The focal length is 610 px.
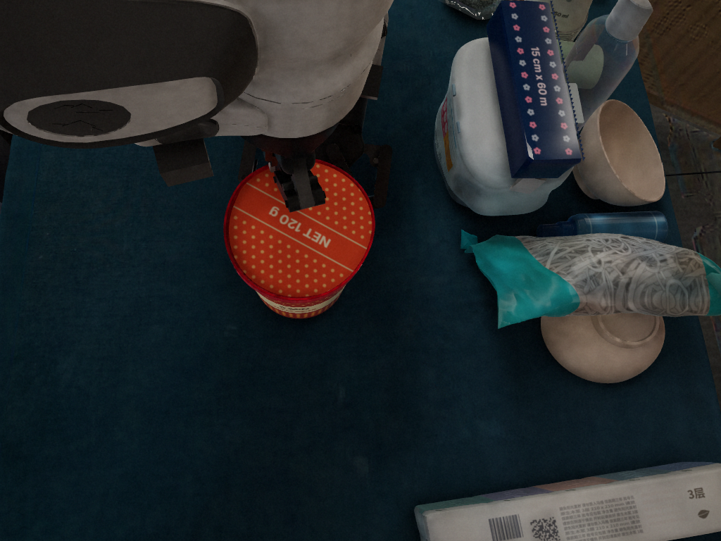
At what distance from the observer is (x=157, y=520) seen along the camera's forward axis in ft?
1.73

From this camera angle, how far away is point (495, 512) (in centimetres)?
48.5

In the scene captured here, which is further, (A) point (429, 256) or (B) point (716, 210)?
(B) point (716, 210)

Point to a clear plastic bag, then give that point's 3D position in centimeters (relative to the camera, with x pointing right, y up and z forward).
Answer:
(571,275), at (17.7, -0.4, 51.1)

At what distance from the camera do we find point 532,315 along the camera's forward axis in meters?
0.49

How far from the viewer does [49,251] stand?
23.38 inches

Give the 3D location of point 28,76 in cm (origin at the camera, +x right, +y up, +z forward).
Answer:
(-9.7, 5.7, 17.8)

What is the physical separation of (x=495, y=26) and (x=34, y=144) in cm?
47.3

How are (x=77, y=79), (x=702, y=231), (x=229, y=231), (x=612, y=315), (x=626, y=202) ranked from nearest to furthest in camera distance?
(x=77, y=79) < (x=229, y=231) < (x=612, y=315) < (x=626, y=202) < (x=702, y=231)

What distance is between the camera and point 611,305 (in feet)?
1.67

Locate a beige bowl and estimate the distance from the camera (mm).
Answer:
(627,141), 666 mm

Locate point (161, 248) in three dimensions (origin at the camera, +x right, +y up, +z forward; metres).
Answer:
(-0.198, 0.022, 0.605)

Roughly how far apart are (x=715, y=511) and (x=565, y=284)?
0.726 feet

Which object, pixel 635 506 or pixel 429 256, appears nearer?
pixel 635 506

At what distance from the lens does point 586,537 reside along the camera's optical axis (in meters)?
0.48

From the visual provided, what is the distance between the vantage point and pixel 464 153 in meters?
0.55

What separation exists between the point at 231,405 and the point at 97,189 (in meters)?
0.26

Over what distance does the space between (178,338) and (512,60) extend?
0.39 meters

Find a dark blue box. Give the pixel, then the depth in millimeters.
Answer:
(545,151), 498 millimeters

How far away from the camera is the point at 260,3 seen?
0.632 feet
